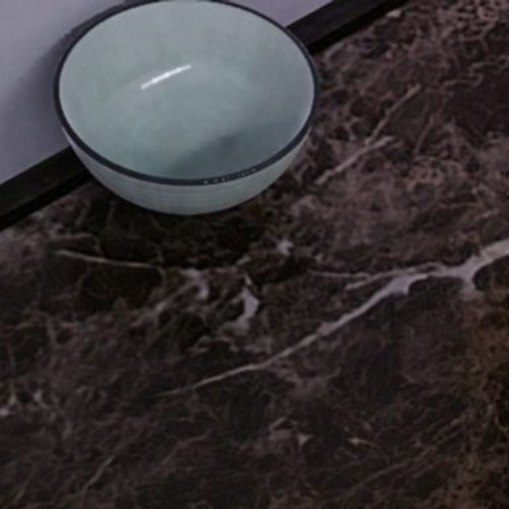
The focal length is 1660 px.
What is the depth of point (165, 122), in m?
0.76
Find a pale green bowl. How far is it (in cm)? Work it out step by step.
Pixel: (154, 131)
Opposite edges: (54, 107), (318, 107)
Size in the image = 318 - 54 = 264 px
Actual size ≈ 11.2 cm
Distance from the camera = focal length × actual size / size in the image = 1660 × 11.2 / 264 = 70.4 cm
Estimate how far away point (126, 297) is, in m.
0.71
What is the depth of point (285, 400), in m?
0.68
